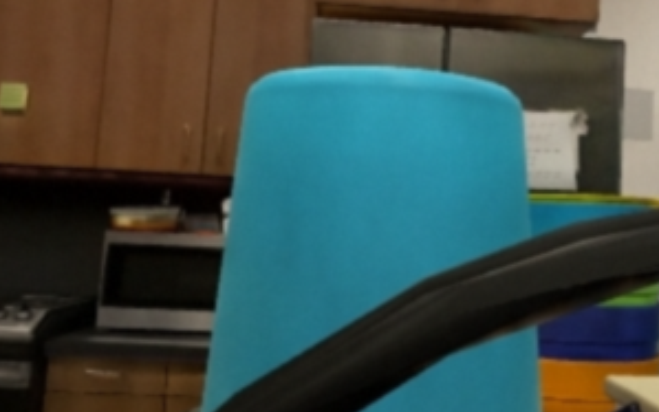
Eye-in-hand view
Question: depth of point (234, 404)
Answer: Around 7.1 cm.

Question: Give the depth of point (285, 380) relative to the camera.
Answer: 7.1 cm or so.

Question: What depth does the camera see point (455, 294) at?
Answer: Approximately 6.6 cm.

Question: I want to know how far point (269, 404) is from the camera.
Answer: Approximately 6.7 cm.

Question: Please report the distance between the lens and point (424, 120).
Answer: Somewhere near 15.0 cm.

Question: camera to point (269, 190) distance pls
Answer: About 15.7 cm from the camera.

